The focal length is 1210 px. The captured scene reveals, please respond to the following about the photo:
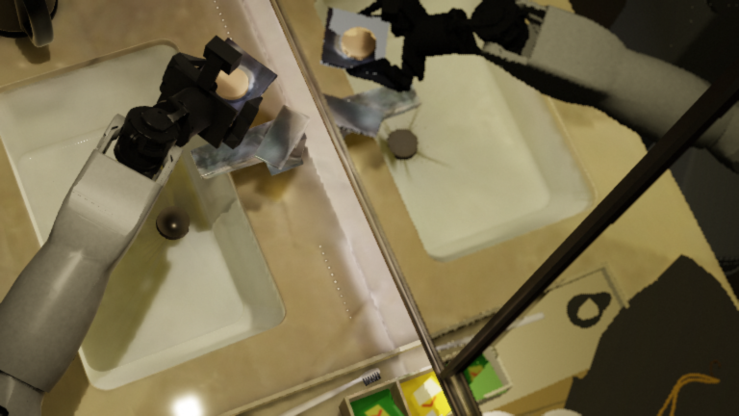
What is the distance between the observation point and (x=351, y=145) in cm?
155.1

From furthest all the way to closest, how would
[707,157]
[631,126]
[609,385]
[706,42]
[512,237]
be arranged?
[512,237] > [609,385] > [631,126] > [707,157] > [706,42]

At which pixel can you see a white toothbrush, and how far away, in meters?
(368,378), 1.686 meters

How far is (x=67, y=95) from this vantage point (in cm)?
184.5

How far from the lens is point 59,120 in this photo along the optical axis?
186.7 centimetres

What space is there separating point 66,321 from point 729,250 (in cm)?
82.3

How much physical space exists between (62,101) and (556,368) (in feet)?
3.229

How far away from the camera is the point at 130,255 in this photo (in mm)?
1861

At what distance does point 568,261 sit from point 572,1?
10.72 inches

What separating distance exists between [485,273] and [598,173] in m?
0.326

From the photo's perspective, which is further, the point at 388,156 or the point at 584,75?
the point at 388,156

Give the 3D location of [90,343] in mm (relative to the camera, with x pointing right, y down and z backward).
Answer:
(-415, 202, -1802)

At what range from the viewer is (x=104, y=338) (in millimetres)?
1808

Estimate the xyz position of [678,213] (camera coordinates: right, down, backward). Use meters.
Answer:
(0.223, 0.004, -0.871)

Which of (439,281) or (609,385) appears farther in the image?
(439,281)

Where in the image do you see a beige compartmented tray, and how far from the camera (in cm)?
(404,407), 162.4 cm

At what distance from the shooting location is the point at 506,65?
103.6cm

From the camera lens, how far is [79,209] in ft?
4.609

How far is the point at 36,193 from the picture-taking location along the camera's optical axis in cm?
186.9
